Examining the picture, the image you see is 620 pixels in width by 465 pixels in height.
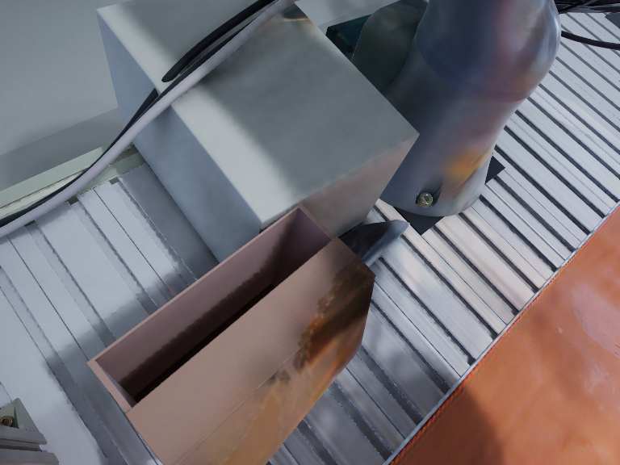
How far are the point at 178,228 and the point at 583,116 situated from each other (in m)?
0.642

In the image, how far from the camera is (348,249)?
0.313 metres

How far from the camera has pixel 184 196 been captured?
1.436 feet

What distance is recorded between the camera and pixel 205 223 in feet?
1.394

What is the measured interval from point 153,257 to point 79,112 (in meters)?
1.171

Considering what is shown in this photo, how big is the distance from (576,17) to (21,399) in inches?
40.78

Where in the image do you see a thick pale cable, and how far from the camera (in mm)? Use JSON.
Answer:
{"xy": [164, 101], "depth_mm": 336}

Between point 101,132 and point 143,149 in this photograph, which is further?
point 101,132

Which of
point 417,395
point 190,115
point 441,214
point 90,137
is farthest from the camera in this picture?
point 90,137

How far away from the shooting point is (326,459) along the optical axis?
40.2 cm

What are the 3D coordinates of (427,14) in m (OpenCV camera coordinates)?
(0.111, -0.205, 0.417)

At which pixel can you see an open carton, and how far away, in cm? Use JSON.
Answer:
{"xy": [270, 348], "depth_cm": 26.9}

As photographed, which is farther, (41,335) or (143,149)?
(143,149)

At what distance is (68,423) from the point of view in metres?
0.366

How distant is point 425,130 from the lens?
1.541 ft

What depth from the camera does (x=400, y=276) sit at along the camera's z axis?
0.497 meters

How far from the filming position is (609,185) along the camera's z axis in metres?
0.638

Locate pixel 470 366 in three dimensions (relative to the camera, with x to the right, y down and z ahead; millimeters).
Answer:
(167, 140, 462)

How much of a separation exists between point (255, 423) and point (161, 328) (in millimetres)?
92
